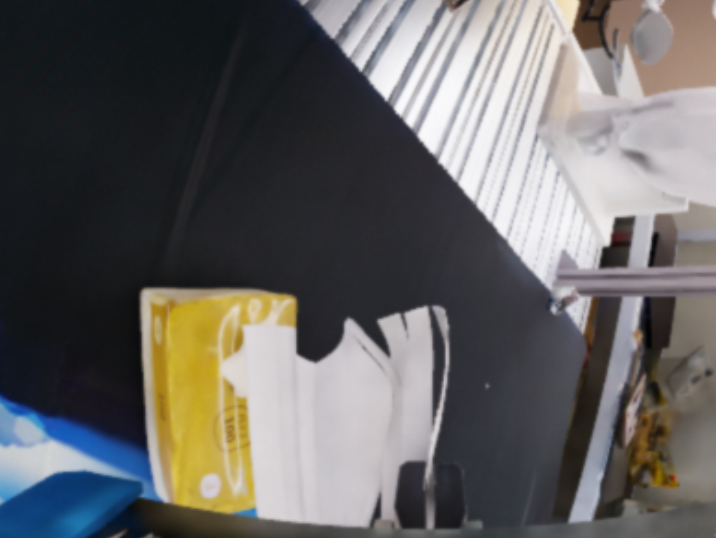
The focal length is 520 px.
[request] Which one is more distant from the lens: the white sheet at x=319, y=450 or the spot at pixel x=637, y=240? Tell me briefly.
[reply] It's the spot at pixel x=637, y=240.
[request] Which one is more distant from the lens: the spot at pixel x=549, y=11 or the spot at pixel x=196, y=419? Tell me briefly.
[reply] It's the spot at pixel x=549, y=11.
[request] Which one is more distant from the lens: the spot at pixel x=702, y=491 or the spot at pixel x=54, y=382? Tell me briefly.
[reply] It's the spot at pixel x=702, y=491.
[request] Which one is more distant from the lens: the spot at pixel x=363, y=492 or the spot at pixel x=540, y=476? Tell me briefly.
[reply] It's the spot at pixel x=540, y=476.
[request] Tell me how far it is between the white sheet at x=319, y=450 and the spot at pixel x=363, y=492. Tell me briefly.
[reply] 2.6 centimetres or so.
